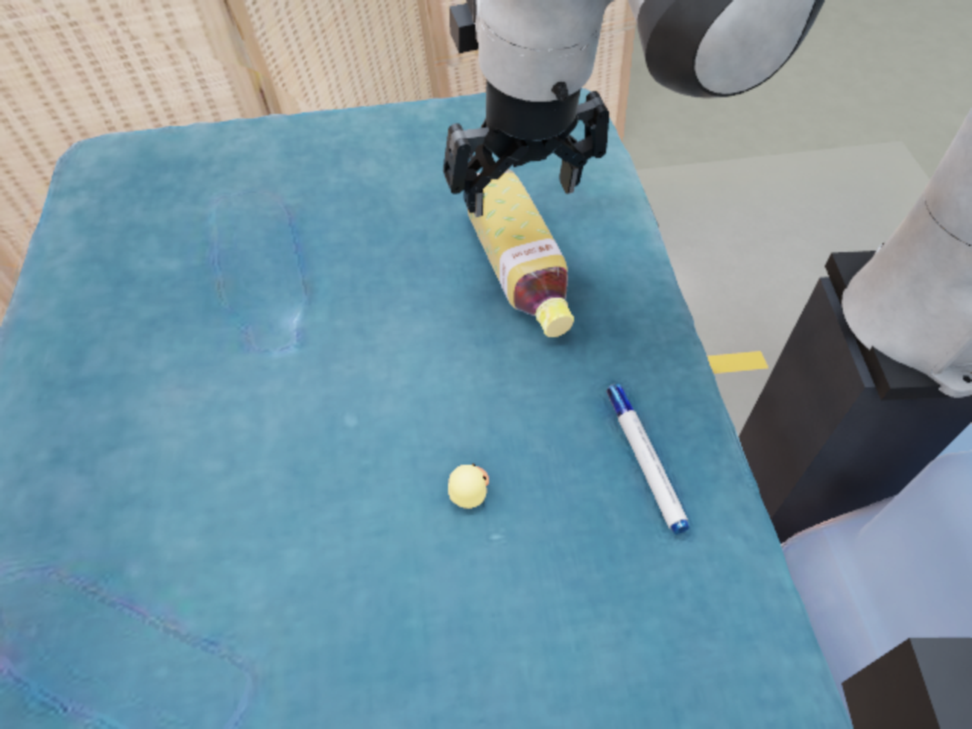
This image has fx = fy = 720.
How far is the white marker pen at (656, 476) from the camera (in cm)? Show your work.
Real size ~ 11.7 cm
Opposite edges: (626, 411), (682, 532)
Apparent size = sqrt((682 - 626)**2 + (532 - 411)**2) = 133 px
Distance from the camera = focal length * real size / apparent size = 720 * 11.7 / 133 = 63.3 cm
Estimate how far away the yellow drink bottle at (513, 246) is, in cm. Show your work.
Real size ~ 7.0 cm
Opposite edges: (489, 259), (548, 229)
Apparent size = sqrt((548 - 489)**2 + (259 - 229)**2) = 66 px
Distance from the camera = focal length * real size / apparent size = 720 * 7.0 / 66 = 76.4 cm
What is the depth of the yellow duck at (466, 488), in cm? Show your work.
Real size ~ 3.7 cm
Opposite edges: (463, 507), (472, 463)
Apparent size = sqrt((472 - 463)**2 + (507 - 463)**2) = 45 px
Distance from the camera = focal length * real size / apparent size = 720 * 3.7 / 45 = 59.2 cm
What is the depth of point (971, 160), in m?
0.545
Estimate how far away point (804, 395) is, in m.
0.816
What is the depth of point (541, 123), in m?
0.561
